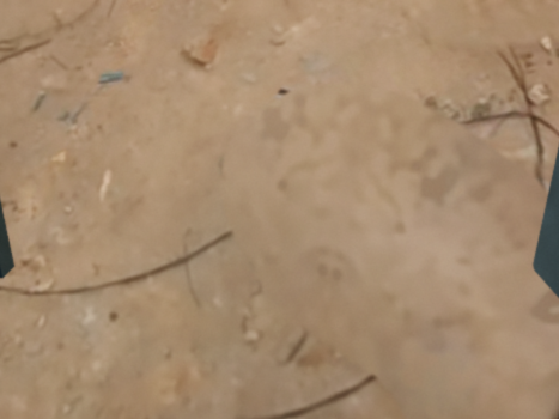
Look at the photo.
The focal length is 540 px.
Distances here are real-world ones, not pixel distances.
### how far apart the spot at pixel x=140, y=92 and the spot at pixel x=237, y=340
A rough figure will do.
7 inches

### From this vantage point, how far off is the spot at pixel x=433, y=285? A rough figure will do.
13 inches

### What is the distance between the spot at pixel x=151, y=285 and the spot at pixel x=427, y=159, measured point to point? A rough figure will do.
8 inches

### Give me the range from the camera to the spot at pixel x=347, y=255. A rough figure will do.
13 inches

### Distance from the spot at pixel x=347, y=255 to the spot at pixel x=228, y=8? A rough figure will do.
8 inches

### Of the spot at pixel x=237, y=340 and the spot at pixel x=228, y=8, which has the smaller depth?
the spot at pixel x=237, y=340

